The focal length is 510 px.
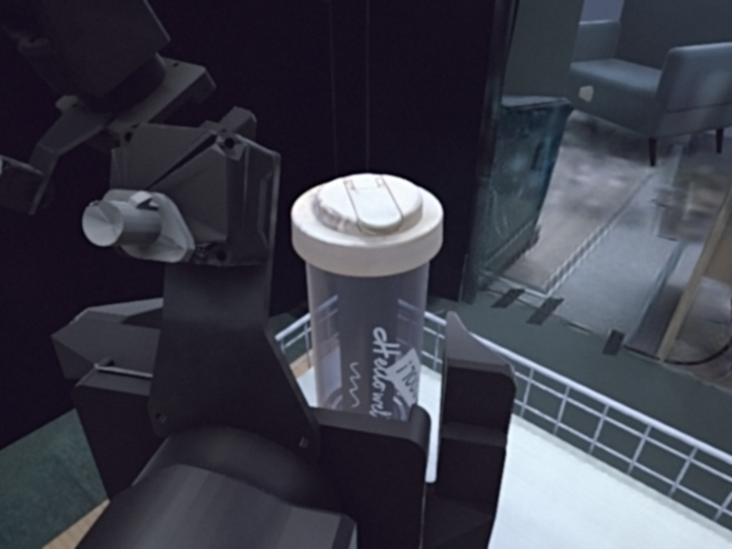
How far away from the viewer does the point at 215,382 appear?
12.6 centimetres

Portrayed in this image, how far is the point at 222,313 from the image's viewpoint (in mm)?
116

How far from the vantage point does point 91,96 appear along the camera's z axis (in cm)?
30.1

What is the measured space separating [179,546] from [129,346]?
0.258ft

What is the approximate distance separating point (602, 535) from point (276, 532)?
0.268 m

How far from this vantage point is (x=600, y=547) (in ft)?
0.964

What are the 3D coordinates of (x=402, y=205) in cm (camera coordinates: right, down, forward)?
(1.8, -3.5, 25.6)

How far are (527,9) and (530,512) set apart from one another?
173.1 cm

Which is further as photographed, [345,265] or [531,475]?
[531,475]

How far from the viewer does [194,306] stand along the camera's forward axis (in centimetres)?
11.7

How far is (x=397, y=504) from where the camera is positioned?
0.137 m

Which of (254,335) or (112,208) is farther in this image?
(254,335)

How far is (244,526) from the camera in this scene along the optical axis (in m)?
0.106

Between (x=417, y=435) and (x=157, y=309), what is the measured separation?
0.109 m

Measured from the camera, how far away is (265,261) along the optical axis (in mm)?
113

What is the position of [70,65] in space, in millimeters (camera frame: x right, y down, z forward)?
(-155, -110, 268)

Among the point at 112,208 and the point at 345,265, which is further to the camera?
the point at 345,265

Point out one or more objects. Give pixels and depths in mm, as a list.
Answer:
- lidded bottle (360,274): 253 mm
